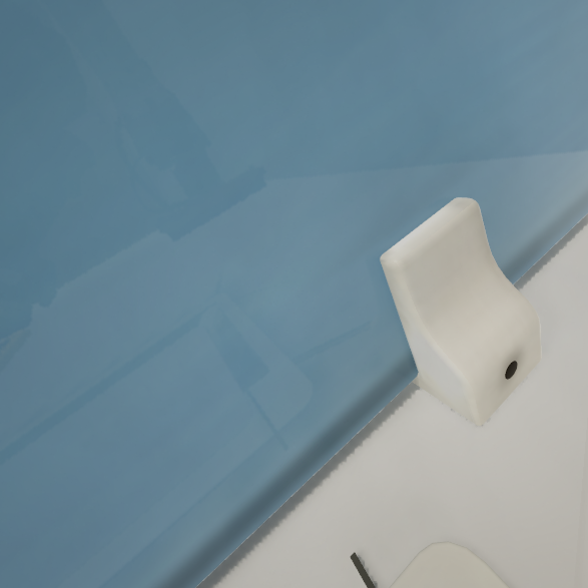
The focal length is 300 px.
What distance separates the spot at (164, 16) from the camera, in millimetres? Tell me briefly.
Close to 40mm.
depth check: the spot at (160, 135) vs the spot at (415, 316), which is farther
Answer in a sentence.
The spot at (415, 316) is the farther one.
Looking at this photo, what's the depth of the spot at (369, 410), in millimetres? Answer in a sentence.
It's 87mm away.
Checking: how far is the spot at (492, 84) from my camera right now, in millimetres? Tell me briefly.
73mm or so.
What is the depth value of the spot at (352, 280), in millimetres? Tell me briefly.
70mm, roughly.
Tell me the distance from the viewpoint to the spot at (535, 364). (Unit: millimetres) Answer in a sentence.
Its depth is about 87mm.
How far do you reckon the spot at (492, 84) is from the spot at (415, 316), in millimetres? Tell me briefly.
Straight line: 61mm.
